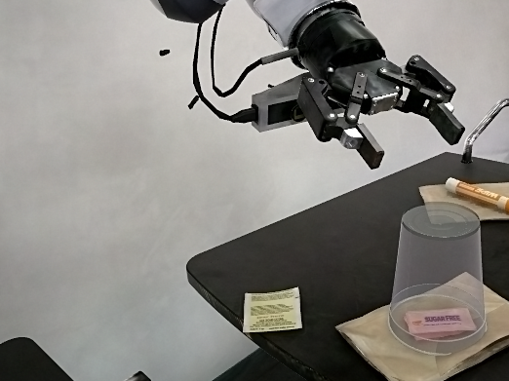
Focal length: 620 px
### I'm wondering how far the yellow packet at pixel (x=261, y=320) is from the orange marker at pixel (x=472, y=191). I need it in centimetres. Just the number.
35.8

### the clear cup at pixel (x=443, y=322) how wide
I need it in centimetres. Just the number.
7.6

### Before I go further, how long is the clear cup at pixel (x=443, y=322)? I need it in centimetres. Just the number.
13.6

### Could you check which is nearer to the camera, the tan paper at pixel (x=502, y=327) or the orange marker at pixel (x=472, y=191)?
tan paper

